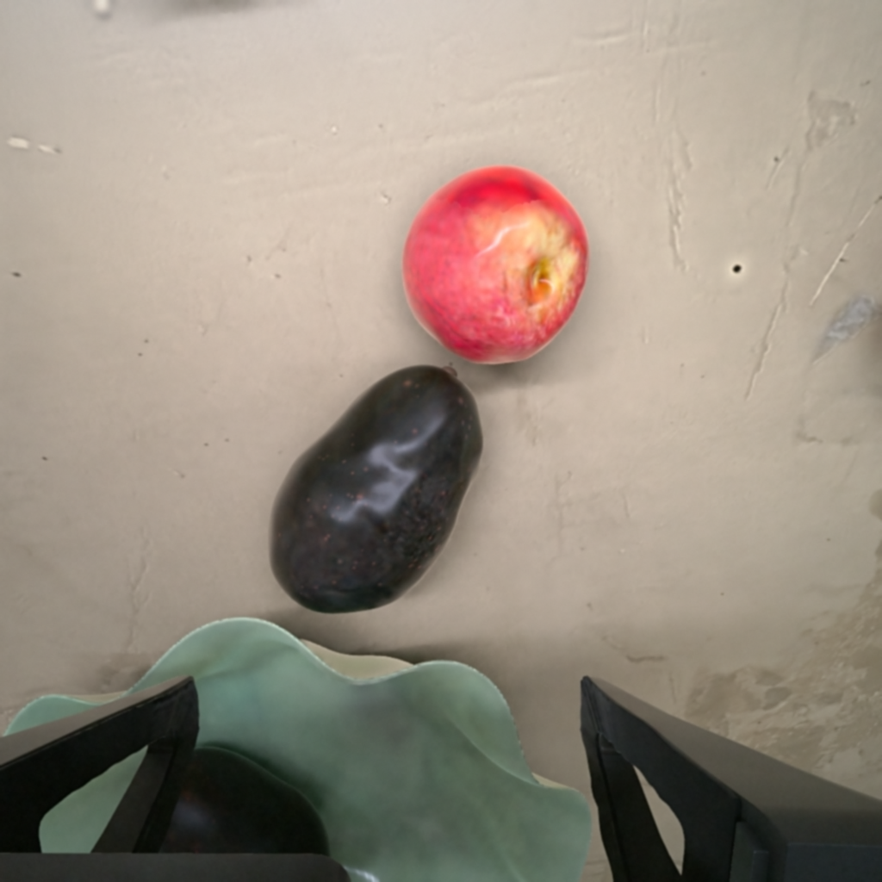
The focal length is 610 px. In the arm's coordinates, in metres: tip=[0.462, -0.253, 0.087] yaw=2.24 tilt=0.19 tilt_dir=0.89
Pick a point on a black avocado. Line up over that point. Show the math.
Black avocado: pixel (388, 518)
Where the gripper would land: (394, 579)
Error right in the picture ~ -0.001 m
Error up in the picture ~ 0.023 m
Picture right, in the arm's axes = (cos(yaw), sin(yaw)) = (cos(2.24), sin(2.24)) = (-0.620, 0.784)
Picture up, in the arm's axes = (-sin(yaw), cos(yaw)) = (-0.784, -0.620)
Move = error right * picture right + error up * picture up = -0.001 * (-0.620, 0.784) + 0.023 * (-0.784, -0.620) = (-0.017, -0.015) m
New position = tip + move = (0.462, -0.253) + (-0.017, -0.015) = (0.445, -0.268) m
Length of the move = sqrt((-0.017)**2 + (-0.015)**2) = 0.023 m
Lined up to begin with (within 0.02 m)? 0.023 >= 0.02, so no
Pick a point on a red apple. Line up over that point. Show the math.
Red apple: pixel (475, 230)
Where the gripper would land: (394, 579)
Error right in the picture ~ 0.024 m
Error up in the picture ~ 0.102 m
Picture right, in the arm's axes = (cos(yaw), sin(yaw)) = (cos(2.24), sin(2.24)) = (-0.620, 0.784)
Picture up, in the arm's axes = (-sin(yaw), cos(yaw)) = (-0.784, -0.620)
Move = error right * picture right + error up * picture up = 0.024 * (-0.620, 0.784) + 0.102 * (-0.784, -0.620) = (-0.095, -0.044) m
New position = tip + move = (0.462, -0.253) + (-0.095, -0.044) = (0.367, -0.297) m
Length of the move = sqrt((-0.095)**2 + (-0.044)**2) = 0.105 m
Lined up to begin with (within 0.02 m)? 0.105 >= 0.02, so no
